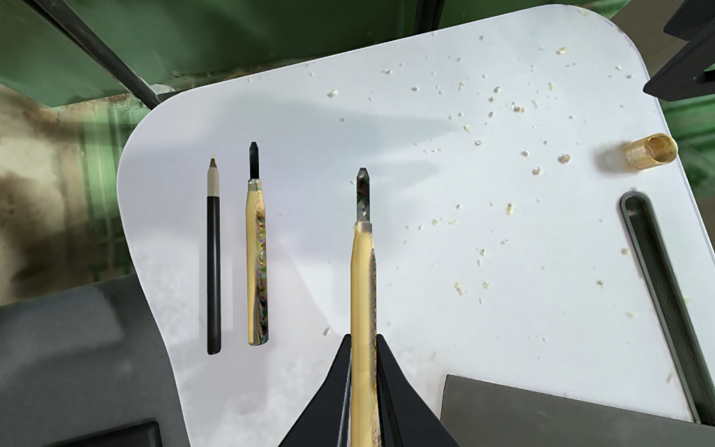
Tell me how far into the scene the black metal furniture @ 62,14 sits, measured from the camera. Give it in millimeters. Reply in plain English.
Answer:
The depth is 239 mm.
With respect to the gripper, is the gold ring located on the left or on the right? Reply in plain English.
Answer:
Right, no doubt.
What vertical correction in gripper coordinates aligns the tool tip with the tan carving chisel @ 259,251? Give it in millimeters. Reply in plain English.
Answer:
Shift 21 mm up.
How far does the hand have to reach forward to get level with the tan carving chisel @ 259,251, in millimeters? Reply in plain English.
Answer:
Something like 53 mm.
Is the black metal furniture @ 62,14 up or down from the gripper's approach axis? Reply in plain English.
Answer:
Move the gripper up.
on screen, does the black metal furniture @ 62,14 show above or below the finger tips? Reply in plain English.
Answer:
In the picture, the black metal furniture @ 62,14 is above the finger tips.
